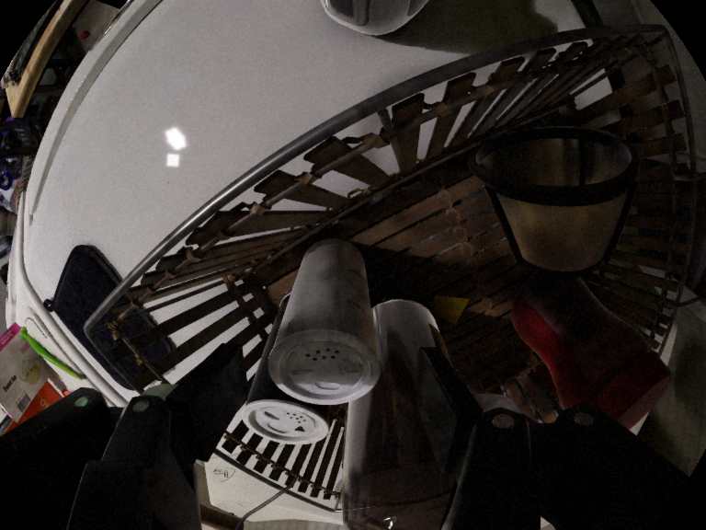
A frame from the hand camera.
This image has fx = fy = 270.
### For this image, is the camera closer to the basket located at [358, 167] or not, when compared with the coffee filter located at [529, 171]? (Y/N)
Y.

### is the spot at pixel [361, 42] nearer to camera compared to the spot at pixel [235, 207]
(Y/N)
N.

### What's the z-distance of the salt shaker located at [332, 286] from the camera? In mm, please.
It's 112 millimetres away.

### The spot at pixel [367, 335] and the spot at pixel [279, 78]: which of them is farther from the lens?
The spot at pixel [279, 78], it's more distant.

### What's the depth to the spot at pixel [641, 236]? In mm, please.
It's 109 millimetres away.

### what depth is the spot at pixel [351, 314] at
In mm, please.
Maybe 99 millimetres.

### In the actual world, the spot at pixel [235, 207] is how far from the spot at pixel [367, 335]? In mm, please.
It's about 62 millimetres.

